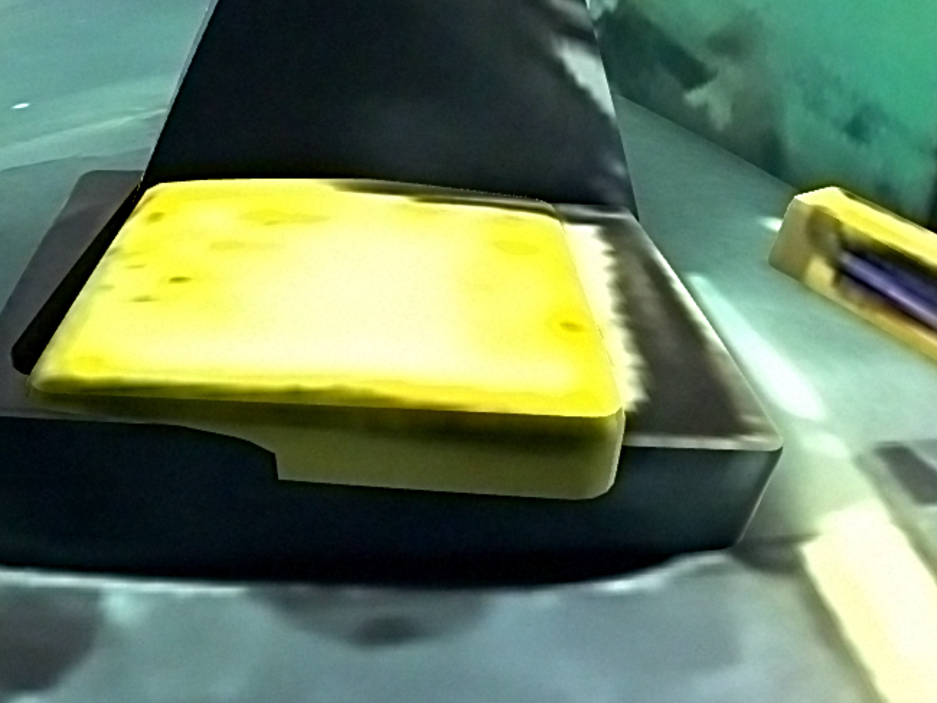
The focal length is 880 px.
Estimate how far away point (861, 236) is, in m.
0.144
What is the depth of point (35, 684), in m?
0.079
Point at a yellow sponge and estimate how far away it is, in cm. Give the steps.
Position in the image: (413, 353)
Edge pixels: (69, 309), (605, 350)
Size in pixels = √((605 - 69)² + (350 - 309)²) = 538 px
Actual size ≈ 5.9 cm
Distance = focal length · actual size / size in pixels = 880 · 5.9 / 538 = 9.7 cm
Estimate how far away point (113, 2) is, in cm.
36.4
